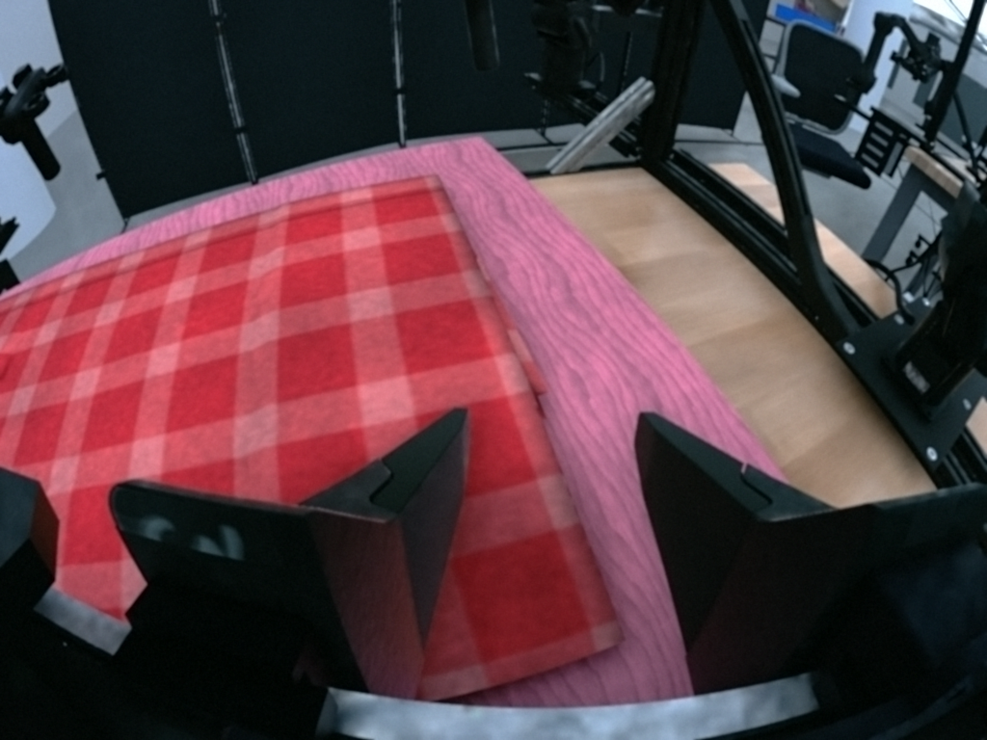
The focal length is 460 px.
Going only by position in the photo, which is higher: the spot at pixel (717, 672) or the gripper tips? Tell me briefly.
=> In the photo, the gripper tips appear higher than the spot at pixel (717, 672).
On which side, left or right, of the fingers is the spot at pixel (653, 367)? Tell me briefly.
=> Right, I think.
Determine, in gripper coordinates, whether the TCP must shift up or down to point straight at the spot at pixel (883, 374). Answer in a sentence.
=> In the gripper frame, pointing straight at the spot at pixel (883, 374) requires the gripper to move down.
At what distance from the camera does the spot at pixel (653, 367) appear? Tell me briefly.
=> Close to 155 mm.
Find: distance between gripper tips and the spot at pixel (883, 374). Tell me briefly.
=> About 317 mm.
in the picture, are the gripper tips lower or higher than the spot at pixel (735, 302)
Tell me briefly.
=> The gripper tips are lower in the picture.
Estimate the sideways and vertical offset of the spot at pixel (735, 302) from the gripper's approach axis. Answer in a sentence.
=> Move the gripper 168 mm right and 24 mm down.
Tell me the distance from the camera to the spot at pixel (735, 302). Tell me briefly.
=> Roughly 332 mm from the viewpoint.
